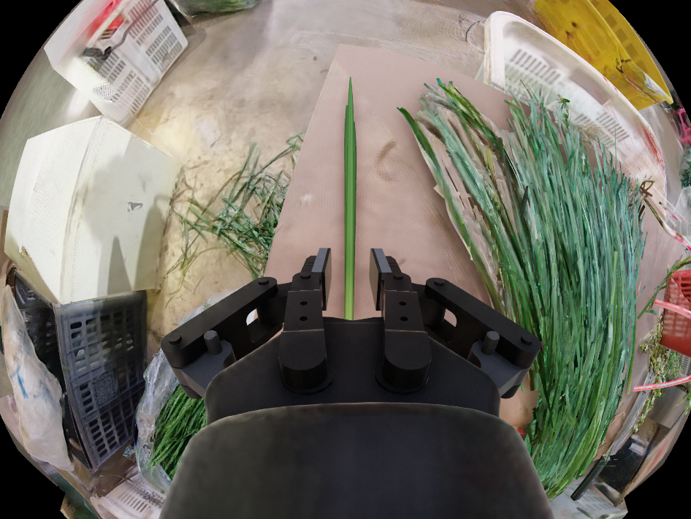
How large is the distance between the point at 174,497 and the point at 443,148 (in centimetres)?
22.8

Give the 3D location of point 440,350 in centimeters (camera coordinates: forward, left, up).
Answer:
(7.2, -2.9, -2.8)

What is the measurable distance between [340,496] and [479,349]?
0.260 ft

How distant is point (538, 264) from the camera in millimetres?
178

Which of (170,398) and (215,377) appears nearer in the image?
(215,377)

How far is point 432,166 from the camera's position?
18.6 centimetres

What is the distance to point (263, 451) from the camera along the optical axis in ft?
0.07

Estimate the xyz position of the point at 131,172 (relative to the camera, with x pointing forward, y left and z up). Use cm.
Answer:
(38.4, 44.0, 18.4)

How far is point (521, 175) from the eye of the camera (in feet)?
0.58

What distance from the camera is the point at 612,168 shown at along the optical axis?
0.17 m

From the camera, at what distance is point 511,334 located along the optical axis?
0.07 metres

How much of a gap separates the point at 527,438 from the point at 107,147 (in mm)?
765

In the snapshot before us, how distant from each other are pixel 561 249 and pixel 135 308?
33.11 inches

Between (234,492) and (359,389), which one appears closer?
(234,492)

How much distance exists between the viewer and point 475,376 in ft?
0.20

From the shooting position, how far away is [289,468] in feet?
0.07

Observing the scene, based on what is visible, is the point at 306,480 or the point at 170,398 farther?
the point at 170,398

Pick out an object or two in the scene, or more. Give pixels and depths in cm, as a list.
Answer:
- white box (73,173): 25.2 cm
- white crate (136,63): 43.3 cm
- long green leaf (349,303): 18.6 cm
- translucent plastic bag (161,377): 42.7 cm
